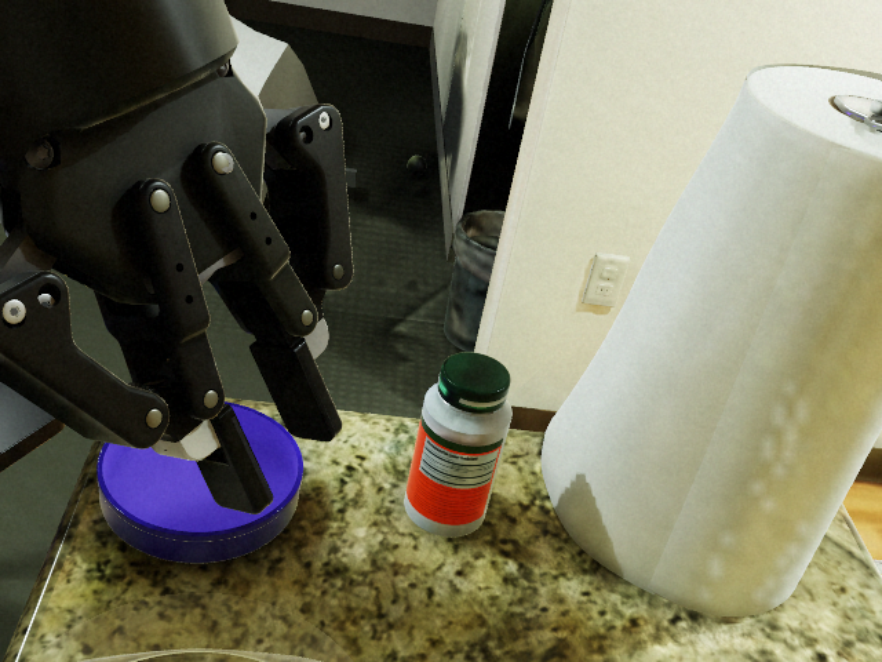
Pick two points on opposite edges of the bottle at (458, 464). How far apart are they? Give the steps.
True span: about 4.9 cm
Opposite edges: (413, 454), (495, 473)
Apparent span = sqrt((495 - 413)^2 + (473 - 454)^2) = 84 px
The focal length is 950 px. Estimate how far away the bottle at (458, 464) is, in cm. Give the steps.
Depth = focal length * true span / apparent span = 950 * 4.9 / 84 = 55.4 cm
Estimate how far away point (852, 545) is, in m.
0.620
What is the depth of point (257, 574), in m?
0.517
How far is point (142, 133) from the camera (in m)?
0.250
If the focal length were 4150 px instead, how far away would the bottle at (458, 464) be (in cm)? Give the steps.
Depth = focal length * true span / apparent span = 4150 * 4.9 / 84 = 242.1 cm
